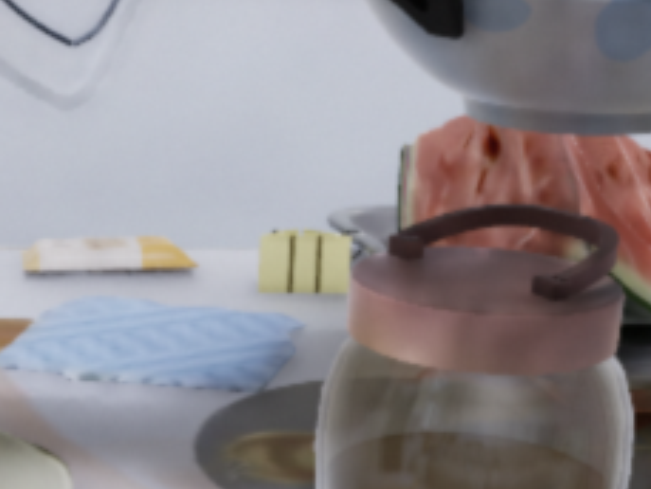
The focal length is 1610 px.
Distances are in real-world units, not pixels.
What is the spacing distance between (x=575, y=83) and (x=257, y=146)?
0.597 m

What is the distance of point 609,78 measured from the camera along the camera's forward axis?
1.806 ft

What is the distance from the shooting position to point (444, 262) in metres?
0.560

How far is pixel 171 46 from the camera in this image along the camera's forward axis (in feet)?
3.628

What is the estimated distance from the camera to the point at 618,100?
56.4 cm

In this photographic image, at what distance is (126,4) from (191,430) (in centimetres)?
48.6

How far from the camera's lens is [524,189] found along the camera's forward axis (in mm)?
818

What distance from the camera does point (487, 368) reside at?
50.6 cm

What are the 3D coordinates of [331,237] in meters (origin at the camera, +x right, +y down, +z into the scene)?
(0.003, -0.004, 0.895)

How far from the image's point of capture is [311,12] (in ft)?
3.681

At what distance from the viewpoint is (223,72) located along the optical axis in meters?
1.118

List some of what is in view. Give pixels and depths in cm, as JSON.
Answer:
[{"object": "glass jar", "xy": [393, 456], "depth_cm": 51.8}, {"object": "yellow binder clip", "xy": [288, 274], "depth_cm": 89.7}, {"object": "blue cloth", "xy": [103, 342], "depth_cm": 78.3}]

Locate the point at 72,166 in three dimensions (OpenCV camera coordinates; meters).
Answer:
(-0.173, -0.053, 1.110)

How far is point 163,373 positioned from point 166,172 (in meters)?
0.402
